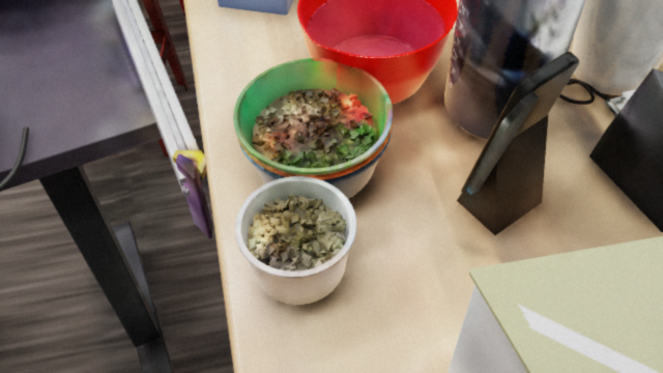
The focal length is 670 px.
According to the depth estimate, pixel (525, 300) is thirteen inches from the camera.
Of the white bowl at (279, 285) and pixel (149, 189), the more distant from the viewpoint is pixel (149, 189).
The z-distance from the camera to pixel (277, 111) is twenty-two inches.
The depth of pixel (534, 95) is sixteen inches.
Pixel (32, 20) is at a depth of thirty-one inches.
